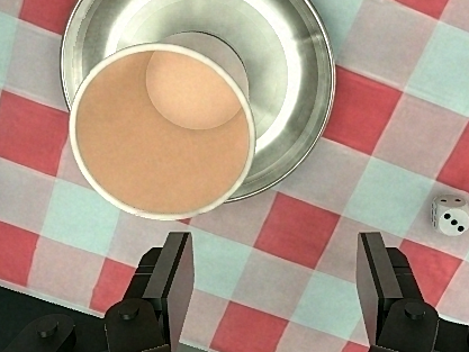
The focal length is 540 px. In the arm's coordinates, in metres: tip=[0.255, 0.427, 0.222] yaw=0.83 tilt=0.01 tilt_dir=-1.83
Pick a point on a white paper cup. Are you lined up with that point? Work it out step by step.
White paper cup: pixel (181, 154)
Going straight down, the gripper lands at: (280, 131)
Error right in the picture: about -0.048 m
Error up in the picture: about 0.001 m
Picture right, in the arm's axes = (cos(yaw), sin(yaw)) = (cos(0.83), sin(0.83)) = (0.675, 0.738)
Picture up, in the arm's axes = (-sin(yaw), cos(yaw)) = (-0.738, 0.675)
Move = error right * picture right + error up * picture up = -0.048 * (0.675, 0.738) + 0.001 * (-0.738, 0.675) = (-0.033, -0.035) m
Goal = tip + move = (0.255, 0.427) + (-0.033, -0.035) = (0.222, 0.392) m
Length of the move = sqrt((-0.033)^2 + (-0.035)^2) = 0.048 m
Lined up (within 0.02 m)? 0.048 >= 0.02, so no
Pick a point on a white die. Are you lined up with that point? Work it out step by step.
White die: pixel (451, 207)
Going straight down, the gripper lands at: (280, 131)
Error right in the picture: about 0.093 m
Error up in the picture: about -0.038 m
Picture right, in the arm's axes = (cos(yaw), sin(yaw)) = (cos(0.83), sin(0.83)) = (0.675, 0.738)
Picture up, in the arm's axes = (-sin(yaw), cos(yaw)) = (-0.738, 0.675)
Move = error right * picture right + error up * picture up = 0.093 * (0.675, 0.738) + (-0.038) * (-0.738, 0.675) = (0.091, 0.043) m
Goal = tip + move = (0.255, 0.427) + (0.091, 0.043) = (0.346, 0.470) m
Length of the move = sqrt(0.091^2 + 0.043^2) = 0.101 m
Lined up (within 0.02 m)? 0.101 >= 0.02, so no
